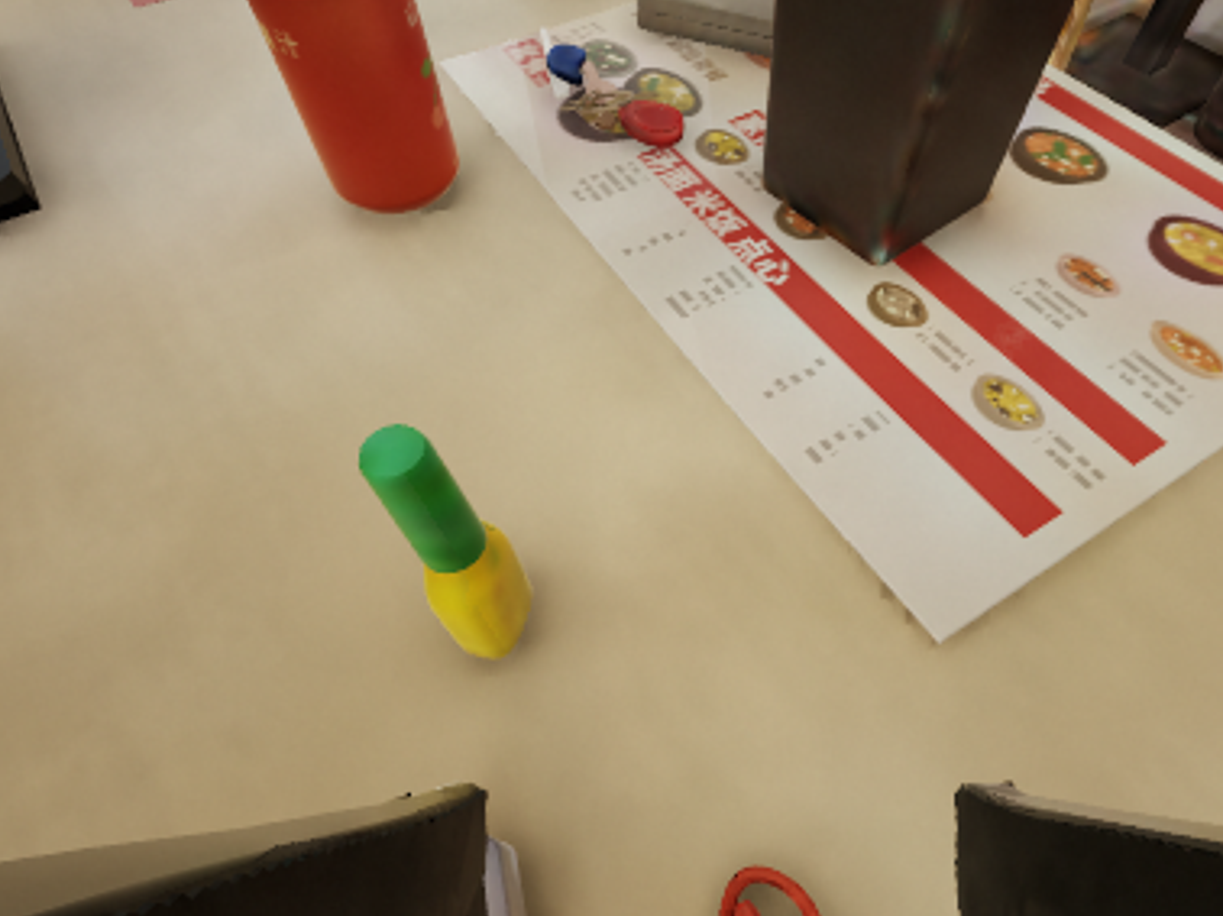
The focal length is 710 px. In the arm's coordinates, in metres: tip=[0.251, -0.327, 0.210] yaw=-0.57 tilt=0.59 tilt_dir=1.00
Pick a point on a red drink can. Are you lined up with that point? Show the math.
Red drink can: at (389, 156)
Where the gripper would land: (691, 899)
Offset right in the picture: about -0.132 m
Offset up in the picture: about 0.289 m
Picture right, in the arm's axes = (cos(yaw), sin(yaw)) = (cos(-0.57), sin(-0.57)) = (0.842, -0.540)
Picture up, in the arm's axes = (-sin(yaw), cos(yaw)) = (0.540, 0.842)
Move = offset right * picture right + offset up * picture up = -0.132 * (0.842, -0.540) + 0.289 * (0.540, 0.842) = (0.045, 0.315) m
Goal = tip + move = (0.251, -0.327) + (0.045, 0.315) = (0.296, -0.012) m
Distance to move = sqrt(0.045^2 + 0.315^2) = 0.318 m
Lined up (within 0.02 m)? 0.318 >= 0.02, so no
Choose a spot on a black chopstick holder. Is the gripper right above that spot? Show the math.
Black chopstick holder: at (884, 24)
Where the gripper would land: (691, 899)
Offset right in the picture: about 0.071 m
Offset up in the picture: about 0.265 m
Picture right, in the arm's axes = (cos(yaw), sin(yaw)) = (cos(-0.57), sin(-0.57)) = (0.842, -0.540)
Picture up, in the arm's axes = (-sin(yaw), cos(yaw)) = (0.540, 0.842)
Move = offset right * picture right + offset up * picture up = 0.071 * (0.842, -0.540) + 0.265 * (0.540, 0.842) = (0.203, 0.185) m
Goal = tip + move = (0.251, -0.327) + (0.203, 0.185) = (0.454, -0.142) m
Distance to move = sqrt(0.203^2 + 0.185^2) = 0.275 m
Lined up (within 0.02 m)? 0.275 >= 0.02, so no
